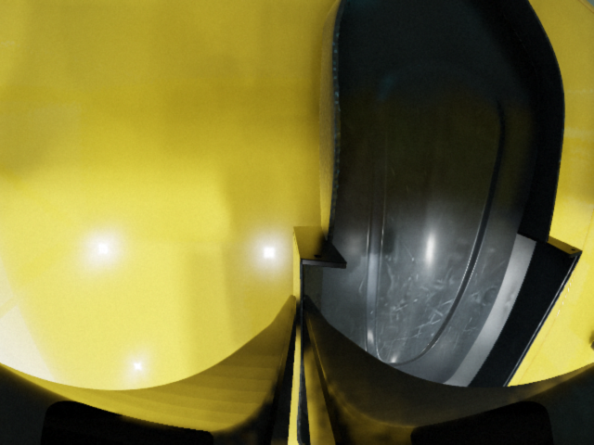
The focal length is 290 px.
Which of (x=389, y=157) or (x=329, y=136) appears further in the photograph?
(x=389, y=157)

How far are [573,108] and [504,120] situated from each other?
105 mm

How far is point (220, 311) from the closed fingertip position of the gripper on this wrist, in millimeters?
69

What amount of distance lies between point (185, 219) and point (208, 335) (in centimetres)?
8.0

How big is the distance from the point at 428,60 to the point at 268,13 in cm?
8.1

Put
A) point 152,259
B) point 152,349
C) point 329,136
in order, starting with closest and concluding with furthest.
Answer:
point 329,136 → point 152,259 → point 152,349

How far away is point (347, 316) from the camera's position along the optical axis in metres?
0.15

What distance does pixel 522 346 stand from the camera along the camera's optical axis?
4.90 inches

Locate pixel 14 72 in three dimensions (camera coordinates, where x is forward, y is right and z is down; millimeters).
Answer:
(108, -194, -103)

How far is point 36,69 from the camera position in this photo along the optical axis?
11.0 cm

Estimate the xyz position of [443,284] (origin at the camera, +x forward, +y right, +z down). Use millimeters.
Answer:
(147, 84, 35)

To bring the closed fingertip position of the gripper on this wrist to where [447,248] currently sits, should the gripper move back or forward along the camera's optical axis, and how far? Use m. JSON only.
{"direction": "forward", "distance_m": 0.019}

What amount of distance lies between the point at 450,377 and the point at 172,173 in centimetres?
23.2

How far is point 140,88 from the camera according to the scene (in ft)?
0.41

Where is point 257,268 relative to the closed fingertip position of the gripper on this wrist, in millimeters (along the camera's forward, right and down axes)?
(36, -23, -9)

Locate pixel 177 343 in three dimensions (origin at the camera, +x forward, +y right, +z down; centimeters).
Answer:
(17.5, -8.2, 8.4)

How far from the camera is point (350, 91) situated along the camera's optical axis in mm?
112

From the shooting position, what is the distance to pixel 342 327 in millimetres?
150

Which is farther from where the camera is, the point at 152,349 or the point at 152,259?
the point at 152,349

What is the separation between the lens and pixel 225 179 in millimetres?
141

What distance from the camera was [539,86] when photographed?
0.11 meters

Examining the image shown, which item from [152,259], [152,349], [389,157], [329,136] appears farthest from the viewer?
[152,349]

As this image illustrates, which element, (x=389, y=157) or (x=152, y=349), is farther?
(x=152, y=349)

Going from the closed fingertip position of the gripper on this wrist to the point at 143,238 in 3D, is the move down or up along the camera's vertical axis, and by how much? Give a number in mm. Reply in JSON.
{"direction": "up", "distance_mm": 25}

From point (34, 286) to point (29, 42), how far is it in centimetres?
18.3

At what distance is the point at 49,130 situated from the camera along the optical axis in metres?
0.12

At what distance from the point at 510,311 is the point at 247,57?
8.39 inches
